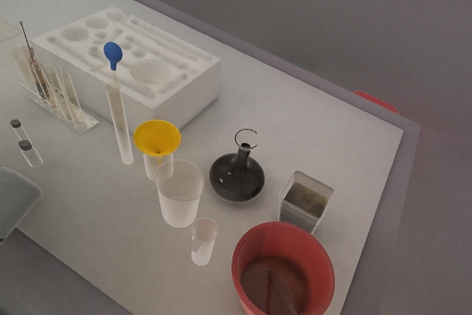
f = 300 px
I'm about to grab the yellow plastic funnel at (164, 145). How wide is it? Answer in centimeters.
11.3 centimeters
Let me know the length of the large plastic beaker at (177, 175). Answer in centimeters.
16.7 centimeters
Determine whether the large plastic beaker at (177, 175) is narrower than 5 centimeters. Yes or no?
no
